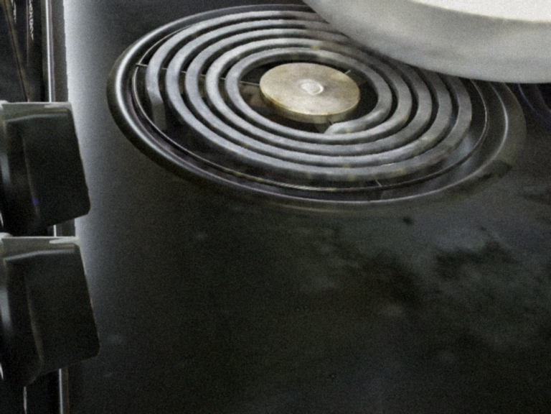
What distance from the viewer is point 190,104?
3.576ft

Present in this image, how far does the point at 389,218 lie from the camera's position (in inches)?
40.27

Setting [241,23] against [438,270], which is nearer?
[438,270]

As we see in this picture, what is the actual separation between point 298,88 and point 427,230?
0.14m

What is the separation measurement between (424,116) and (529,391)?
0.792 feet

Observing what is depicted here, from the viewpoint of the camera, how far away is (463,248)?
1.01 m

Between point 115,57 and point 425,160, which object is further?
point 115,57

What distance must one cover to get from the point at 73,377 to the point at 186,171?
189mm

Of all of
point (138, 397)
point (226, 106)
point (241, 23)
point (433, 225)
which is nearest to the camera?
point (138, 397)

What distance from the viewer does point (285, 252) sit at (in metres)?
0.99

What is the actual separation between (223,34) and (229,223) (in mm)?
192

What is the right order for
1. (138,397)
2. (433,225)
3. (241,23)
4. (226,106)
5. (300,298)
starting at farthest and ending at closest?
(241,23) > (226,106) > (433,225) > (300,298) > (138,397)

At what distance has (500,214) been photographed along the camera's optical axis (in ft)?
3.40

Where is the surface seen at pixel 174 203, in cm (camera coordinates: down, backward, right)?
(-0.2, -101.5, -5.3)

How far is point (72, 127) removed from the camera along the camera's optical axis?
1.954 ft

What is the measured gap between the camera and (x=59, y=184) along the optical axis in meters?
0.60

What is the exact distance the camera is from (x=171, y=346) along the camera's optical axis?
2.984 ft

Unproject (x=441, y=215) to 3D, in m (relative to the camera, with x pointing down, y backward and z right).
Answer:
(0.004, -1.031, 0.089)

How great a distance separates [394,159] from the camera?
1063mm

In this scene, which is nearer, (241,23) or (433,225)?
(433,225)

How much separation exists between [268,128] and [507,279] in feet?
0.56

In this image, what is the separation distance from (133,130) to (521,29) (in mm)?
225

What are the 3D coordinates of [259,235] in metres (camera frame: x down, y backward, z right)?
(0.015, -0.997, -0.008)
